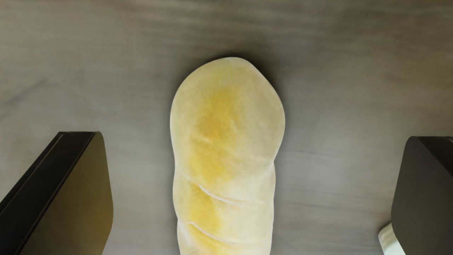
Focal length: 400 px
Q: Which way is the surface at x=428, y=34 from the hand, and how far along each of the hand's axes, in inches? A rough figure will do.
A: It's 2 inches right, 1 inch up and 1 inch forward.
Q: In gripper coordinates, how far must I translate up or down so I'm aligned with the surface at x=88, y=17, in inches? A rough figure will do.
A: The up/down offset of the surface at x=88, y=17 from the tool axis, in the gripper frame, is 1 inch up.
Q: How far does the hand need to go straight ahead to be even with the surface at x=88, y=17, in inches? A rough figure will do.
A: The surface at x=88, y=17: 1 inch.
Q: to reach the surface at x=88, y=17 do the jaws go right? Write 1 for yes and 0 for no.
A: 0
